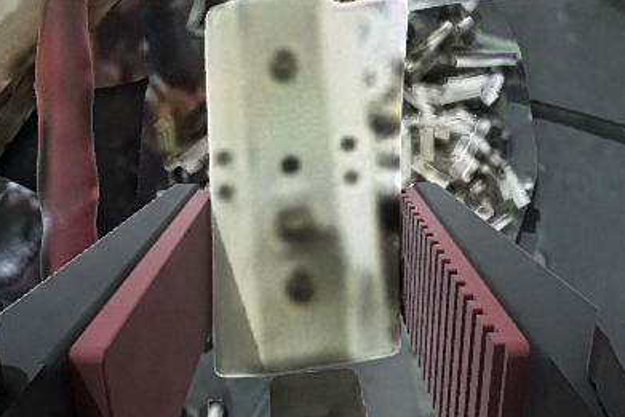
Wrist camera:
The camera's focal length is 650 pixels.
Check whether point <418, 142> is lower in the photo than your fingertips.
No
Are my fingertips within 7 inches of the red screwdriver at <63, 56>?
Yes
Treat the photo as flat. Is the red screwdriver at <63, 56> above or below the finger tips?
Above
